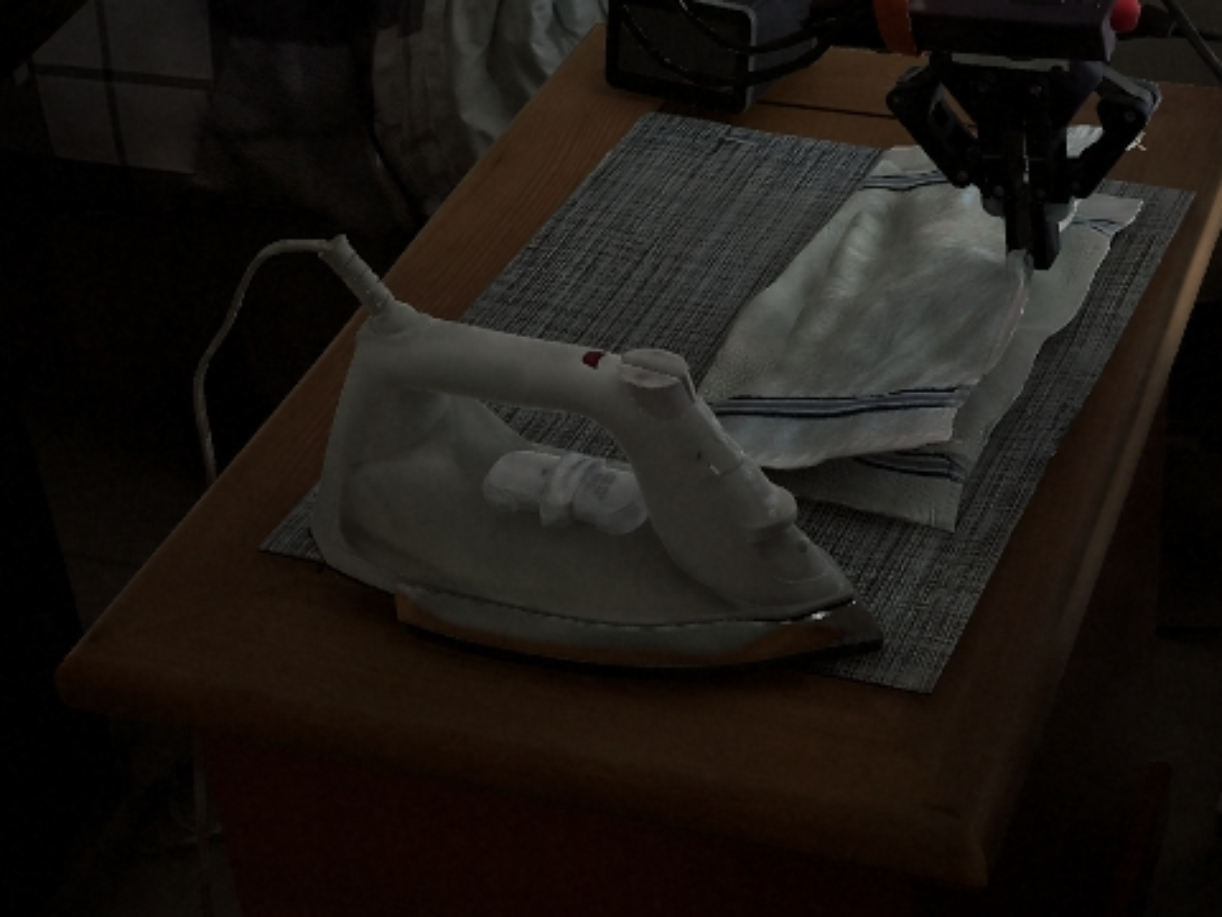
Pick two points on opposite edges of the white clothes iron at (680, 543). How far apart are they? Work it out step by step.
Actual size ≈ 24.4 cm
Opposite edges: (333, 420), (870, 611)
Size in pixels = √((870 - 333)² + (611 - 420)²) = 570 px
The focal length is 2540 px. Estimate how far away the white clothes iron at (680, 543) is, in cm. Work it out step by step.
Distance = focal length × actual size / size in pixels = 2540 × 24.4 / 570 = 108.7 cm
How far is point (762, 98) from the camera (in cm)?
151.2
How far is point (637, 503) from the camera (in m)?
1.090
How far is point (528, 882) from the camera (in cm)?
115.7
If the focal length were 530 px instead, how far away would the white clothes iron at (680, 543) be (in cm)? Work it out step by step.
Distance = focal length × actual size / size in pixels = 530 × 24.4 / 570 = 22.7 cm
